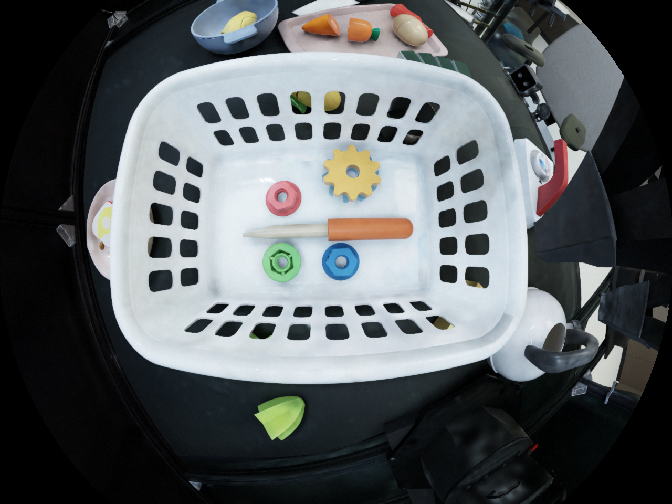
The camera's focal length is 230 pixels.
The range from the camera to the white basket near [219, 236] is 8.3 inches.
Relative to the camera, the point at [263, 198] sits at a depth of 8.3 inches.
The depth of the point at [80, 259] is 7.1 inches.
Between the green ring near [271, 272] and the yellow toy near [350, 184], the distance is 4.1 inches.
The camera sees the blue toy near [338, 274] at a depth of 7.9 inches.
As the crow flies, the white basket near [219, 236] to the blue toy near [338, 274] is 4.8 inches.
